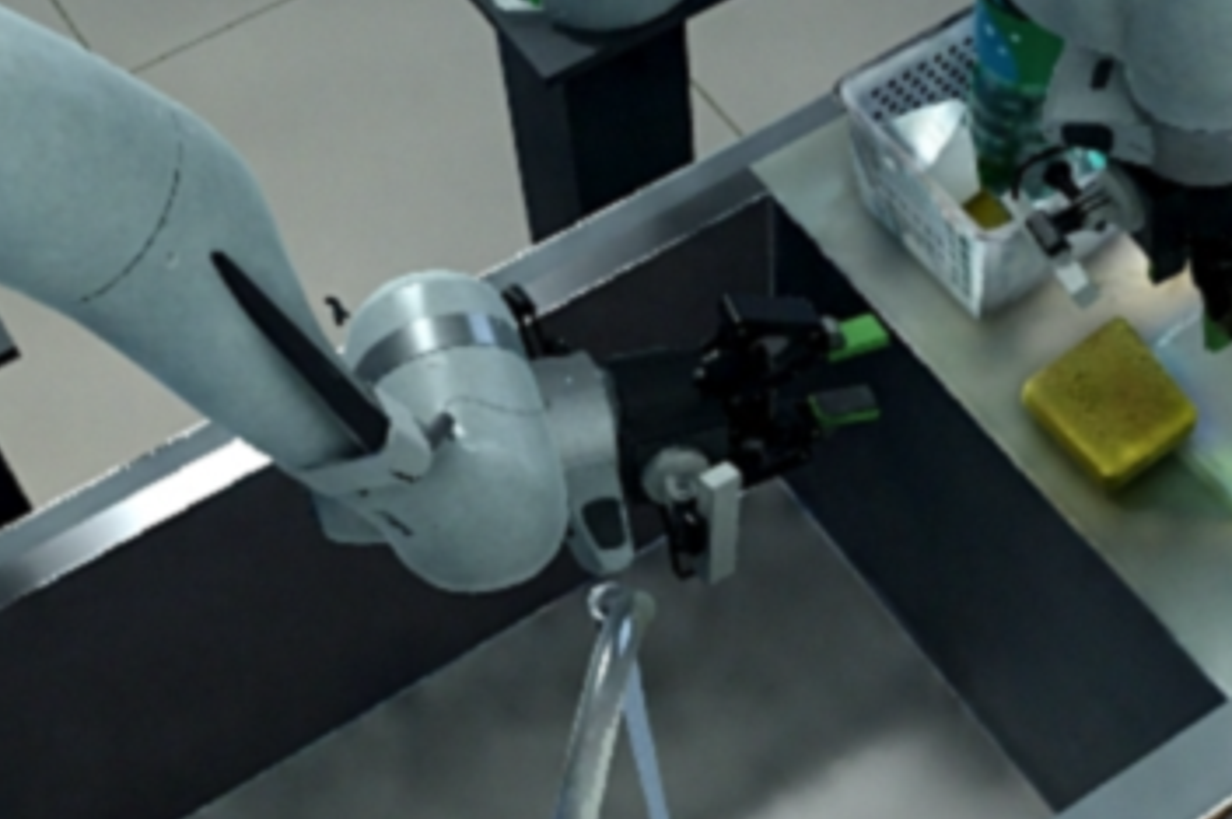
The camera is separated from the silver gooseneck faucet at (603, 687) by 0.922 m.
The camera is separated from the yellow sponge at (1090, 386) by 1.378 m.
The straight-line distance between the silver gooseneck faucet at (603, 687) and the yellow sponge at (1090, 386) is 0.554 m.
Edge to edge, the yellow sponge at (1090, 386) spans 0.085 m.
